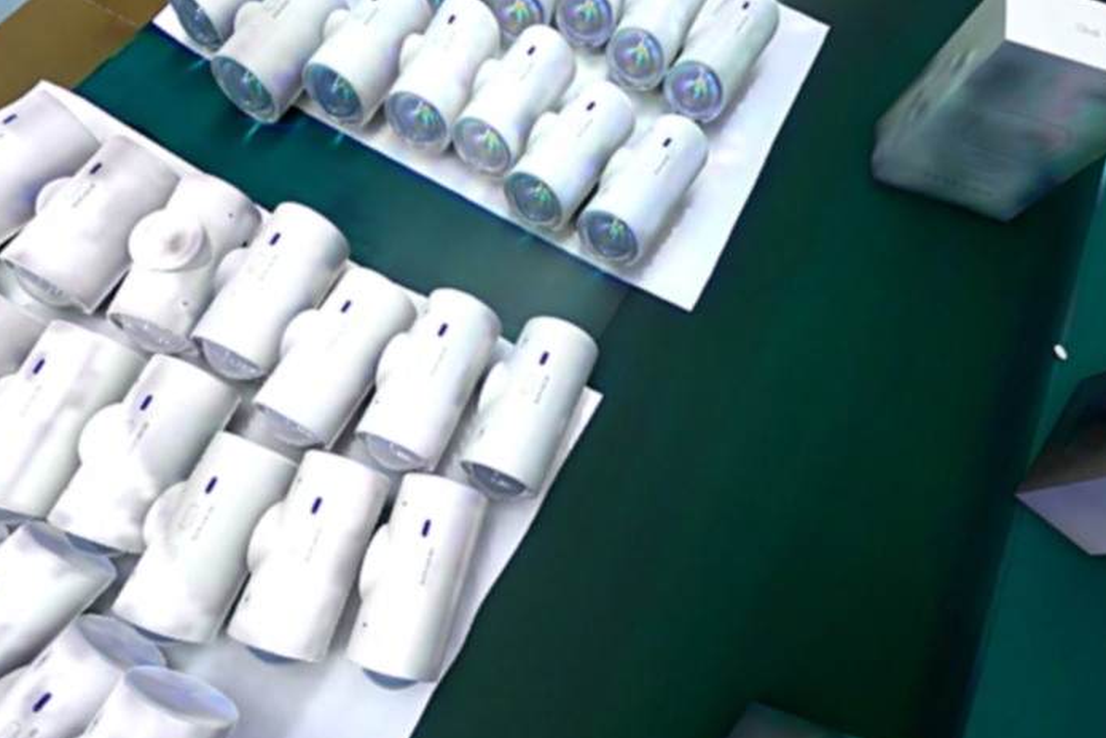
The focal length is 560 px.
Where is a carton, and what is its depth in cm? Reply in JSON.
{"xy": [1038, 69], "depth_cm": 33.7}
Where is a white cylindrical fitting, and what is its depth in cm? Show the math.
Pixel: (337, 77)
Endpoints: (325, 23), (398, 65)
Apparent span = sqrt((398 - 325)^2 + (65 - 23)^2) = 84 px
Real span: about 5.4 cm
Distance = focal length * real span / apparent span = 560 * 5.4 / 84 = 36.0 cm
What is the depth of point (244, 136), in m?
0.393
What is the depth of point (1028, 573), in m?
0.354
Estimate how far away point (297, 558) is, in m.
0.268
